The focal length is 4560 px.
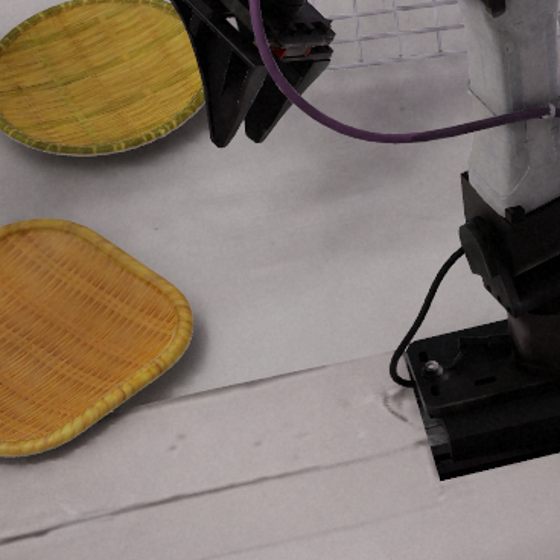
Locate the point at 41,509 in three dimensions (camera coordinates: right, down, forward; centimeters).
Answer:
(-16.2, 15.6, 311.0)

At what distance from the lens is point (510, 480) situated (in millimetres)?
3080

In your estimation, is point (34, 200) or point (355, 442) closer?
point (355, 442)

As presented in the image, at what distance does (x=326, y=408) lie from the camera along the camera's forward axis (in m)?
3.149

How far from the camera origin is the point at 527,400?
3.122 meters

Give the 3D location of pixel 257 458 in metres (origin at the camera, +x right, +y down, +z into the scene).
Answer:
(-0.015, 0.122, 3.122)

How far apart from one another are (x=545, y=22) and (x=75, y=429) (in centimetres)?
45.9

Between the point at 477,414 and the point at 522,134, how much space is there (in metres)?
0.226

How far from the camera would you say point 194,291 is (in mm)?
3263

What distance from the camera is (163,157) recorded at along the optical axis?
3.372 meters

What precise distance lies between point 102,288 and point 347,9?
35.0 centimetres

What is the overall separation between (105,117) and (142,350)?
0.260 m

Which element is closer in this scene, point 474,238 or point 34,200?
point 474,238

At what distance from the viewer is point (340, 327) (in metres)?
3.219

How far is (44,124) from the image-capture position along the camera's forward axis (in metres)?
3.393

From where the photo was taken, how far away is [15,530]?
3099 mm
